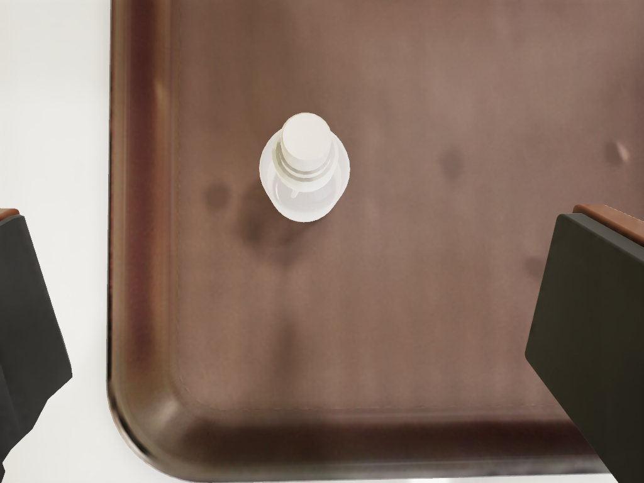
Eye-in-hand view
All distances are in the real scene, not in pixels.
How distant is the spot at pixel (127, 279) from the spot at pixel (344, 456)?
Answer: Around 0.129 meters.
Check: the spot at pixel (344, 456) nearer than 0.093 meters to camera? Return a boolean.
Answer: False
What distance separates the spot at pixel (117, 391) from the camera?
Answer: Around 0.192 meters.
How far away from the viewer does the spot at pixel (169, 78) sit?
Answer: Around 0.212 meters.
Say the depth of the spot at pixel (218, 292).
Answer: Around 0.212 meters.
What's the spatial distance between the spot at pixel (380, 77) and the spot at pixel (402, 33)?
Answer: Around 0.026 meters.
